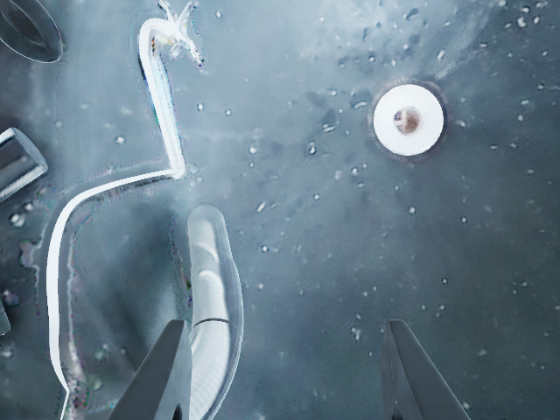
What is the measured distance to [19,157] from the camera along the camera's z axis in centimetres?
23.9

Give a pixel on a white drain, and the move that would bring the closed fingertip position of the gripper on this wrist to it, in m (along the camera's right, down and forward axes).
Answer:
(400, 115), offset (0.101, -0.107, 0.391)

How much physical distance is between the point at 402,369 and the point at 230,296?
0.20 m

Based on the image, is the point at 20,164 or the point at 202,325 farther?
the point at 202,325

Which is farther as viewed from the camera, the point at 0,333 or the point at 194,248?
the point at 194,248

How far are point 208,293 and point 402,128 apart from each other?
27.9 cm

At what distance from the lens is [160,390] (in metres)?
0.10

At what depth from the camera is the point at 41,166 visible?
0.808ft

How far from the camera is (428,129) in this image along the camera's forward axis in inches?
20.10

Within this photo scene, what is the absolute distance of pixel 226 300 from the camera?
0.968 feet

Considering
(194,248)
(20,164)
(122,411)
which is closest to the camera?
(122,411)

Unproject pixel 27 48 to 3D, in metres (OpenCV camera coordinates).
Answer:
(-0.095, -0.061, 0.226)

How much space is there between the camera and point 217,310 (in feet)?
0.95

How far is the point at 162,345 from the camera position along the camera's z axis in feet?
0.35

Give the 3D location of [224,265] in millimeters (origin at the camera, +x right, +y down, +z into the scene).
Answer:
(-29, 29, 314)

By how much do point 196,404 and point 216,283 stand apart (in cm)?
7.1

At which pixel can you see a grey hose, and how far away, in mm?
(212, 295), 297 mm

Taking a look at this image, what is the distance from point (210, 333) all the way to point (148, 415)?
0.620 ft

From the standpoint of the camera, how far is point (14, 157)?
9.39 inches
